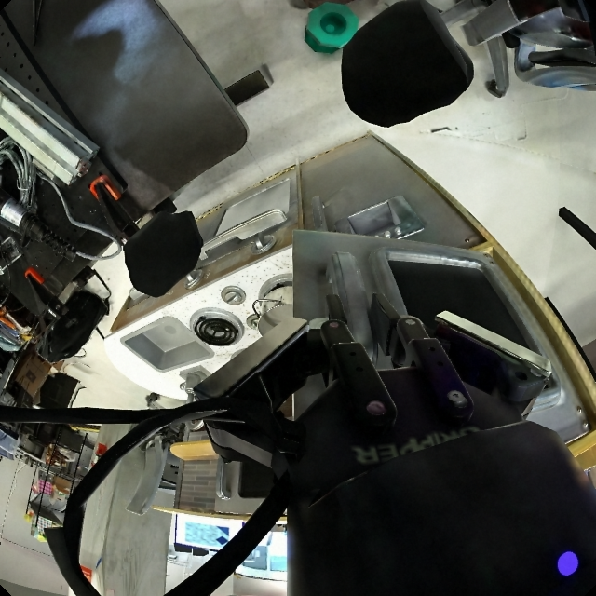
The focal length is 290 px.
The camera sees the green stand near column 332, row 24 at a depth of 50.8 cm.
From the viewpoint of this photo, the backpack near column 64, row 342 is 111.8 cm away.
Point column 272, row 267 is farther from the camera than the grey cable near column 29, row 173 by 32.9 cm.
The camera's distance to point column 250, row 304 comes out to 61.6 cm.
A string stretched from the backpack near column 64, row 342 to the green stand near column 332, row 24 would measure 172.7 cm.
